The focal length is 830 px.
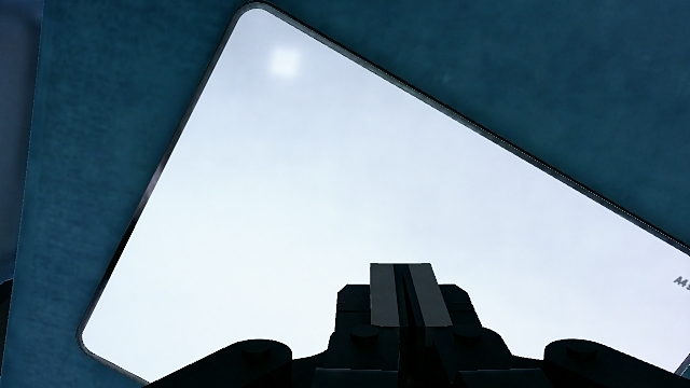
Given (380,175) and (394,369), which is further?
(380,175)

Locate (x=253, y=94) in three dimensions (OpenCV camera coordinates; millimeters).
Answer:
(-46, -50, 416)

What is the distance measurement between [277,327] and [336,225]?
0.226ft

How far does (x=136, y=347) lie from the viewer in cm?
46.8

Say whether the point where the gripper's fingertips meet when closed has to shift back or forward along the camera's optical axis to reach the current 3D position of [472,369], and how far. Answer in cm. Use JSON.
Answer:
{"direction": "back", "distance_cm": 5.0}

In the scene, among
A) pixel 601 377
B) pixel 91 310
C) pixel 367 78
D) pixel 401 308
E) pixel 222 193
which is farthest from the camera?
pixel 91 310

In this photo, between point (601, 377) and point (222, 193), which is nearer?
point (601, 377)

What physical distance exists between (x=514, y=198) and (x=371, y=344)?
29.2 centimetres

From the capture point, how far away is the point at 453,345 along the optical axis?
14.0 cm

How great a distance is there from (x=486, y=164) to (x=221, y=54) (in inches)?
5.62

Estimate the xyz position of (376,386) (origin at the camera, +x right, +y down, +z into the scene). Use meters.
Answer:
(0.004, 0.027, 0.116)

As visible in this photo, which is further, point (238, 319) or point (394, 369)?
point (238, 319)

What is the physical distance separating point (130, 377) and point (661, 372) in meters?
0.391

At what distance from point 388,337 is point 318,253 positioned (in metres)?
0.297

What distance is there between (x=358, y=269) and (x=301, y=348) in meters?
0.058

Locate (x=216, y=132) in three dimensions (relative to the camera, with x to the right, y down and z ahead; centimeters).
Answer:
(-6.6, -3.2, 42.4)

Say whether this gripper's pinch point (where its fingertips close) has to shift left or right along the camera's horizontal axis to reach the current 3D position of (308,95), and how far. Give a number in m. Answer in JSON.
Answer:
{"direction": "left", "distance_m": 0.030}

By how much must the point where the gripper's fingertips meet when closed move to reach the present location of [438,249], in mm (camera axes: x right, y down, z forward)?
(36, 2, 251)

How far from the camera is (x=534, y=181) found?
0.416 meters

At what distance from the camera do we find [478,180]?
0.419m

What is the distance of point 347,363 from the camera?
0.134 metres

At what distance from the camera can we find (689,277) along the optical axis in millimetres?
425

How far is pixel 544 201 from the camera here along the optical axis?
16.50 inches

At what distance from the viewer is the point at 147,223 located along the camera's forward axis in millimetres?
443

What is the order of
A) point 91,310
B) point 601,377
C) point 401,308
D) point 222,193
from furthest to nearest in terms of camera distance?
point 91,310
point 222,193
point 401,308
point 601,377

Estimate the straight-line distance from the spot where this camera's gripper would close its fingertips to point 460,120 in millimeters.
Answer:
241

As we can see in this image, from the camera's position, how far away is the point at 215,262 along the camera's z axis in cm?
44.7
